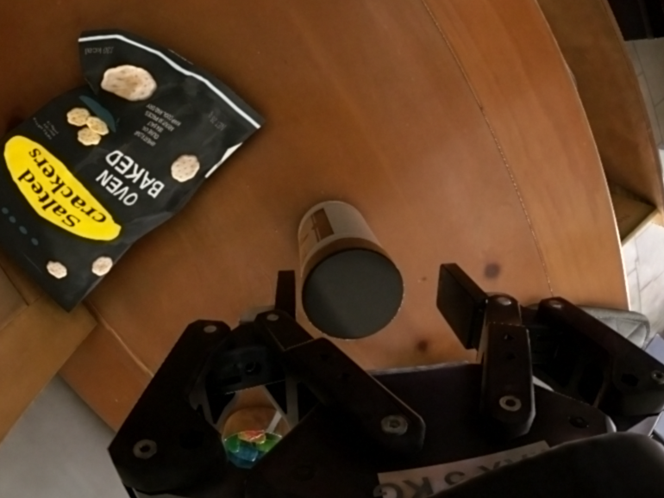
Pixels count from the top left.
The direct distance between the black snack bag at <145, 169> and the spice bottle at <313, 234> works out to 9.7cm.
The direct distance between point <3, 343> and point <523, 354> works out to 25.3cm.
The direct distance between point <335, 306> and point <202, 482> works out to 10.6cm.
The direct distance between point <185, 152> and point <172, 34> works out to 7.7cm.
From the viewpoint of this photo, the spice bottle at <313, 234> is 19.5cm away.
